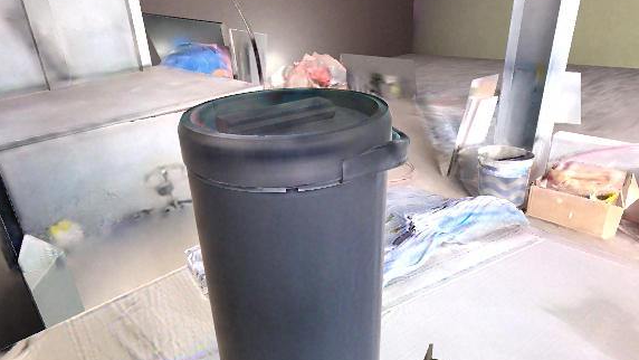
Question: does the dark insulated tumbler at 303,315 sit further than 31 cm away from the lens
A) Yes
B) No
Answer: B

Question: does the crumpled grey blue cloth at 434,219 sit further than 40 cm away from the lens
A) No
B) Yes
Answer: B

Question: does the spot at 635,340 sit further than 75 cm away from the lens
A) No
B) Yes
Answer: A

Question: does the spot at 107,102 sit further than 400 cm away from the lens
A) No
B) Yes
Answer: A

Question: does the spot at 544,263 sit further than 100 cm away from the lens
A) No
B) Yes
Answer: A

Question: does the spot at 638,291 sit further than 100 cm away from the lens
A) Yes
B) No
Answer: B

